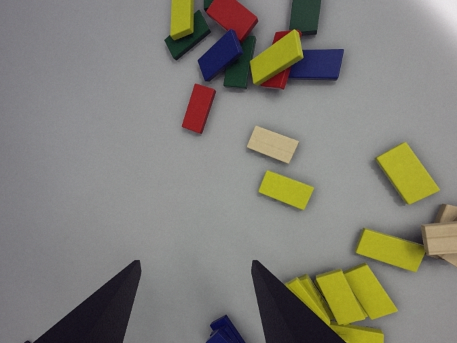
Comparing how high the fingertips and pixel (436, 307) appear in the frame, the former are higher.
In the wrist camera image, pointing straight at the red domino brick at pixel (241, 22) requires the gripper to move up.
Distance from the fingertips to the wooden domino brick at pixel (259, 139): 12.9 centimeters.
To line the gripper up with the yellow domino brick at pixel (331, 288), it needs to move 10.9 centimeters right.
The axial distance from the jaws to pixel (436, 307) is 2.3 centimeters.
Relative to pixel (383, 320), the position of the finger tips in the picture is higher.
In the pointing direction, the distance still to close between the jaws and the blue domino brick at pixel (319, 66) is 11.6 centimeters.
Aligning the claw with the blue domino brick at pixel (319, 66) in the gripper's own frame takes 9.5 centimeters right and 9.7 centimeters up.
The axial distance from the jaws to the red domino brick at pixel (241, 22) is 14.5 centimeters.
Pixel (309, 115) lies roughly 15.7 centimeters from the fingertips.
